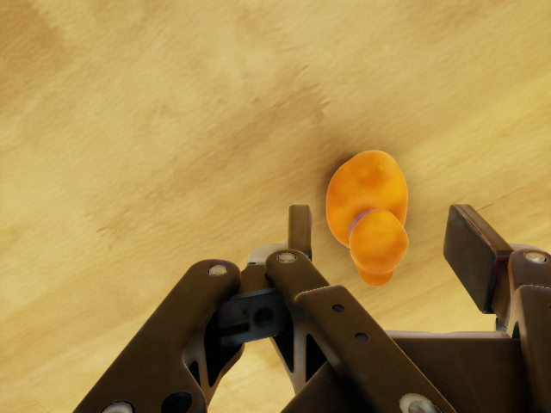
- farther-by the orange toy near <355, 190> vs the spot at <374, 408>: 122 millimeters
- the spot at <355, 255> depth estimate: 179 millimeters
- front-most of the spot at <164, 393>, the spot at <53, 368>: the spot at <164, 393>
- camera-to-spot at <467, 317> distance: 245 millimeters
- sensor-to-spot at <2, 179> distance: 218 millimeters
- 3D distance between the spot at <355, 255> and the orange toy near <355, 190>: 30 millimeters
